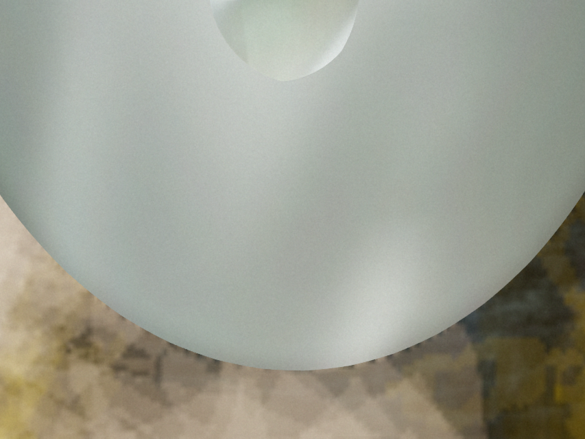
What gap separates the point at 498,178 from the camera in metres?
0.02

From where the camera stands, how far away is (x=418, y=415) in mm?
18

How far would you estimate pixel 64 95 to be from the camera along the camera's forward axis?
0.02 metres

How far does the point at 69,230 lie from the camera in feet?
0.07

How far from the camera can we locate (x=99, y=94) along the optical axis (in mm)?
18

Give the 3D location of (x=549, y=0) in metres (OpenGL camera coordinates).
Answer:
(0.008, 0.007, -0.017)

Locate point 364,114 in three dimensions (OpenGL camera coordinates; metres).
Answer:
(0.002, 0.003, -0.018)

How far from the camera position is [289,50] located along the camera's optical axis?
0.09 m

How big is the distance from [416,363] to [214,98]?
1.1cm

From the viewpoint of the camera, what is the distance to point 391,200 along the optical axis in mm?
19

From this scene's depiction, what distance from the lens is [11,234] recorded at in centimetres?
1.6

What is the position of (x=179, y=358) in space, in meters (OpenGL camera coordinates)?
(-0.004, -0.004, -0.017)

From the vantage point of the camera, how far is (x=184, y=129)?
0.02 metres
